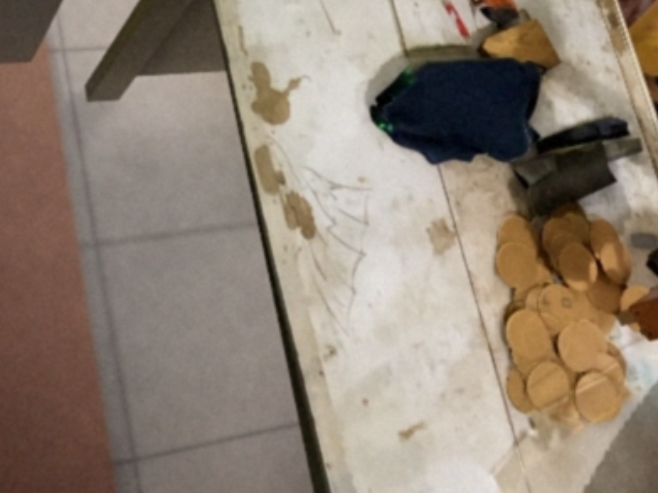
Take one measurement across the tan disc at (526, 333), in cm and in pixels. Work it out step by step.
Physical size ≈ 5.7 cm
Opposite edges: (526, 309), (526, 359)
Size in the image = 359 − 309 = 50 px
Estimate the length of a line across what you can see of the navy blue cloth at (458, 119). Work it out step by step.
Physical size ≈ 12.4 cm
Opposite edges: (457, 60), (459, 161)
Size in the image = √((459 − 457)² + (161 − 60)²) = 101 px
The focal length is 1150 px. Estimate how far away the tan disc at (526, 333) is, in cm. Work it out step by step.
Depth = focal length × physical size ÷ size in the image = 1150 × 5.7 ÷ 50 = 131.1 cm
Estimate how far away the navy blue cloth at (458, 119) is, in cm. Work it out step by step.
Depth = focal length × physical size ÷ size in the image = 1150 × 12.4 ÷ 101 = 141.2 cm
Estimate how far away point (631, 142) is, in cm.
151.7
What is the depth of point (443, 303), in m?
1.308
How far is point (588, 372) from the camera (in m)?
1.344
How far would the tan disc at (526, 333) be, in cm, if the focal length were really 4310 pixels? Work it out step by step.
Depth = focal length × physical size ÷ size in the image = 4310 × 5.7 ÷ 50 = 491.3 cm
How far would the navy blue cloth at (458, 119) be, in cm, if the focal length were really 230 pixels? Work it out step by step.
Depth = focal length × physical size ÷ size in the image = 230 × 12.4 ÷ 101 = 28.2 cm
